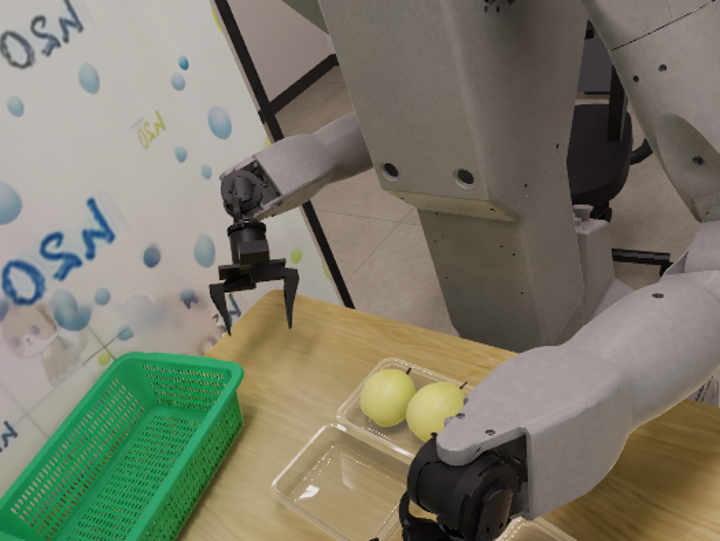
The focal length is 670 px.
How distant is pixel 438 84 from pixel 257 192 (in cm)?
36.3

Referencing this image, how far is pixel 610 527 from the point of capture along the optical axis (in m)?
0.750

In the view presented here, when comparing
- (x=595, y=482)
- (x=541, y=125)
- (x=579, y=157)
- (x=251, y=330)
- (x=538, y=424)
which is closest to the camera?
(x=538, y=424)

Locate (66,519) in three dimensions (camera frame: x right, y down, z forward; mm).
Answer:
(-437, 371, 980)

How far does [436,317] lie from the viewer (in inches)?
87.24

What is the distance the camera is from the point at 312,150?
1102mm

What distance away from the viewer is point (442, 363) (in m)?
1.019

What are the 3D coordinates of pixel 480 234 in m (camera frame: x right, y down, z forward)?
(0.179, -0.054, 1.005)

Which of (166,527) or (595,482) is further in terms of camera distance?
(166,527)

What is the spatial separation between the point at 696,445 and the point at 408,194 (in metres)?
0.477

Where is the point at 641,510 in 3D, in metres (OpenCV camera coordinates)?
(0.312, 0.266, 0.756)

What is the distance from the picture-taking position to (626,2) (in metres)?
0.673

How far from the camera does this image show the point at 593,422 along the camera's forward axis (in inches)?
20.60

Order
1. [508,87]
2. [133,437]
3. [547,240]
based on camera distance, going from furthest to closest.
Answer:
[133,437]
[547,240]
[508,87]

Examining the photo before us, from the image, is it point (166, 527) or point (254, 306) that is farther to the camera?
point (254, 306)

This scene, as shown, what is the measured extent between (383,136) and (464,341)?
346 millimetres

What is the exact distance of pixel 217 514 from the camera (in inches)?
36.39

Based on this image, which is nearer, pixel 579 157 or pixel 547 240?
pixel 547 240

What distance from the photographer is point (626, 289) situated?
1.411 m

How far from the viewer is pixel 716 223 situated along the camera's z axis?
0.741m

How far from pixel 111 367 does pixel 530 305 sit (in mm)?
680

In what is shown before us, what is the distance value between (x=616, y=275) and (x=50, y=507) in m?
1.736

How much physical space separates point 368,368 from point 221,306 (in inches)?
9.90
